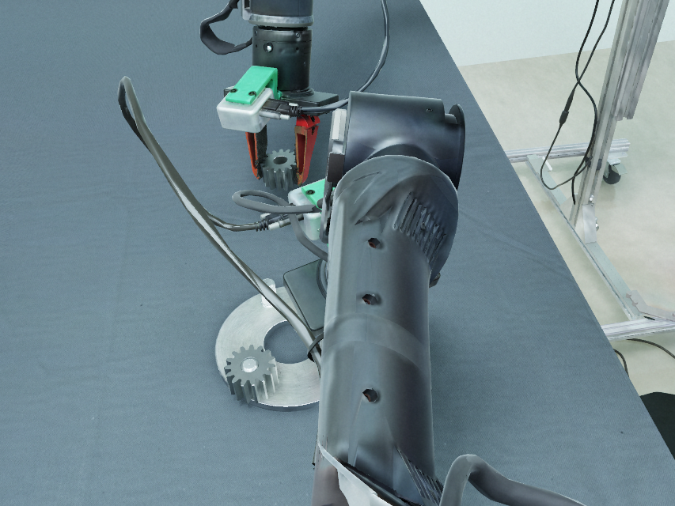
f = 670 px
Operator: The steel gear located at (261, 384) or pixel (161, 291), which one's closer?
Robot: The steel gear located at (261, 384)
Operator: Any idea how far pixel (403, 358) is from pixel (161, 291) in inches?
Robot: ~17.4in
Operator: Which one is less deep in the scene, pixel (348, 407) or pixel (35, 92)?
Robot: Pixel (348, 407)
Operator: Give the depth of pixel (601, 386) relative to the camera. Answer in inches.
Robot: ~21.9in
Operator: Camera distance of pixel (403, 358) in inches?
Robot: ~10.6in
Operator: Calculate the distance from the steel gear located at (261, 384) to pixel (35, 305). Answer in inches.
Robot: ~10.7in
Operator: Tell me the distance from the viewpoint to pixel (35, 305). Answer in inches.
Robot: ~25.8in
